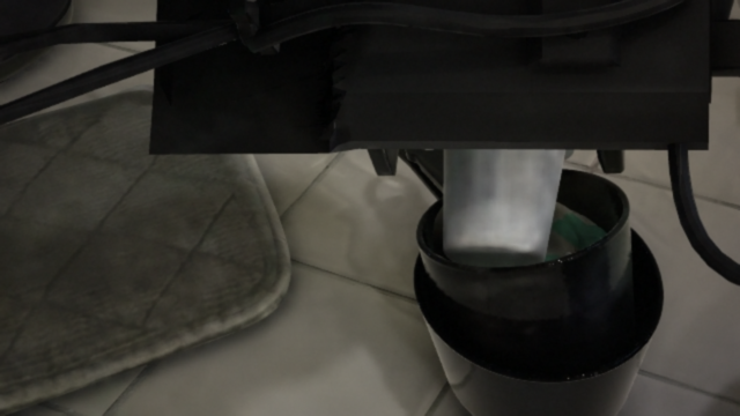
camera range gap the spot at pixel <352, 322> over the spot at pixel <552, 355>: 8.1 centimeters
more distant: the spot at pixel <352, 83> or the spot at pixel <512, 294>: the spot at pixel <512, 294>
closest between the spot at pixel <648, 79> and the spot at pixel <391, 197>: the spot at pixel <648, 79>
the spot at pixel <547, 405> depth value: 48.0 centimeters
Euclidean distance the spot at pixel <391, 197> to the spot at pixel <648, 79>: 34.1 centimeters
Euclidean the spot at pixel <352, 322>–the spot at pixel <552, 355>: 10.8 centimeters
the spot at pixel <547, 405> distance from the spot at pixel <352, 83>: 21.1 centimeters
